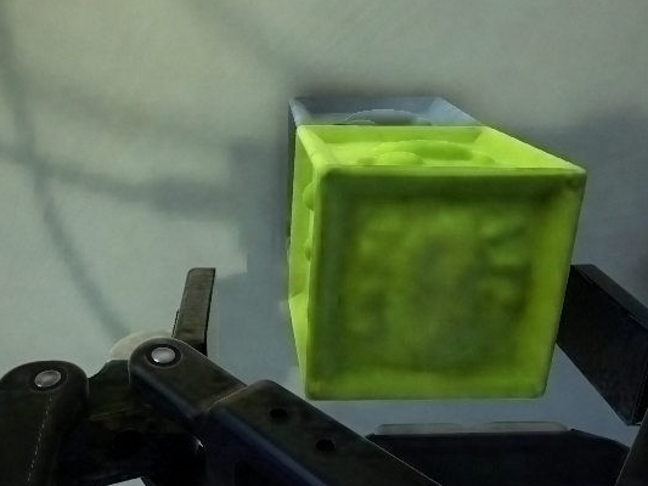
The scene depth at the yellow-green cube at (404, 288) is 0.13 m.
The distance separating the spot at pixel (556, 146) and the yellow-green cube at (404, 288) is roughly 0.13 m.
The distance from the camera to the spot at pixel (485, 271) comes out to 0.14 m.
